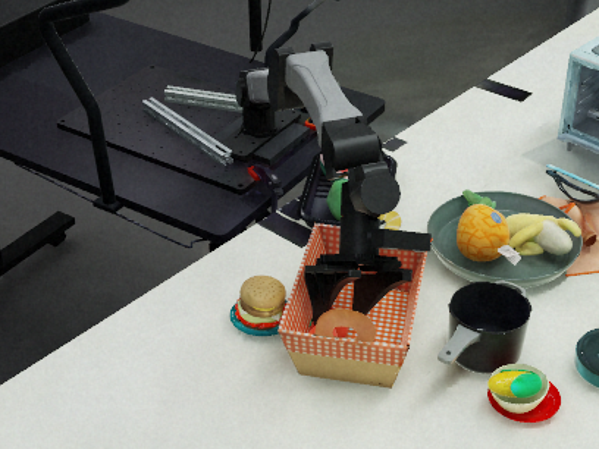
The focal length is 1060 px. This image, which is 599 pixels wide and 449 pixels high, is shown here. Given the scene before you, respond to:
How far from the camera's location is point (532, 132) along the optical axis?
2.07 meters

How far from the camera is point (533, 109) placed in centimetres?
214.4

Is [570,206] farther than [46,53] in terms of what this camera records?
No

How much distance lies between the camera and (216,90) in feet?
7.36

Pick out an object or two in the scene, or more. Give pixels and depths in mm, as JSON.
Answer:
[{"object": "yellow stuffed banana", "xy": [521, 231], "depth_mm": 1703}, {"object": "black pot", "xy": [482, 308], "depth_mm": 1567}, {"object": "orange stuffed pineapple", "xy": [474, 241], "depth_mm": 1668}]

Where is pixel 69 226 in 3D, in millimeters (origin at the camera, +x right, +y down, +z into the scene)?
(-666, 7, 3090)

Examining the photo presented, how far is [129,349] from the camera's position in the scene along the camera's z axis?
61.23 inches

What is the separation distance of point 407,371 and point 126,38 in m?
1.28

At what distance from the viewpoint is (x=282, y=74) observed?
1.67m

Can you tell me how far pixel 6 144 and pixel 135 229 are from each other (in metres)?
1.12

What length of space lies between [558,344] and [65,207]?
81.26 inches

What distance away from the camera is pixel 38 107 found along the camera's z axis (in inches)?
86.73

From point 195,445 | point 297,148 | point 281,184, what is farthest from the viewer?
point 297,148

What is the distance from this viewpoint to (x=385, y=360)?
4.706 feet

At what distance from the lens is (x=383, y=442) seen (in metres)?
1.40

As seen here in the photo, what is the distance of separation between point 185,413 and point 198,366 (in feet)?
0.31

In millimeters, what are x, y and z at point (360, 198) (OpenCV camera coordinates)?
(82, -34, 1429)

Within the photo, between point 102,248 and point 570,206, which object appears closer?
point 570,206
